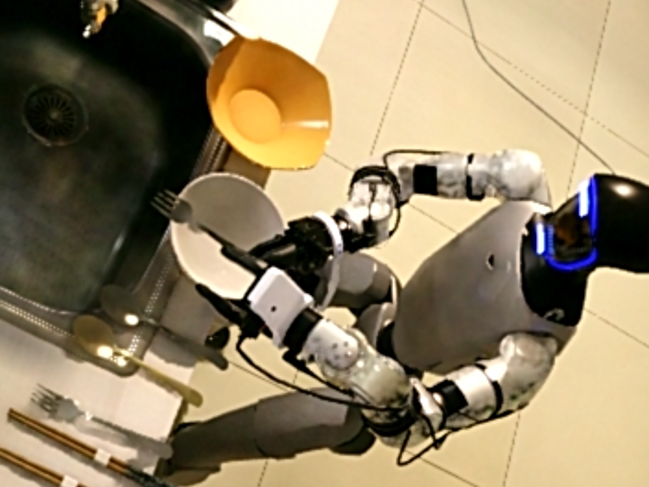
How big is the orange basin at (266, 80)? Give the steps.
Actual size: about 19.5 cm
Edges: (208, 74), (329, 135)
Size in the image = sqrt((329 - 208)^2 + (135 - 74)^2) = 136 px
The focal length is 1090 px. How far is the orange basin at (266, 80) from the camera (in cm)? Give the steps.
Depth = focal length * actual size / size in the image = 1090 * 19.5 / 136 = 156.3 cm
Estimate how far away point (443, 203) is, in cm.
280.0
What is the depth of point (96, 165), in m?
1.653
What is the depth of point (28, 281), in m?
1.538
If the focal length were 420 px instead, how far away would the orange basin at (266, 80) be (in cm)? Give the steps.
Depth = focal length * actual size / size in the image = 420 * 19.5 / 136 = 60.2 cm
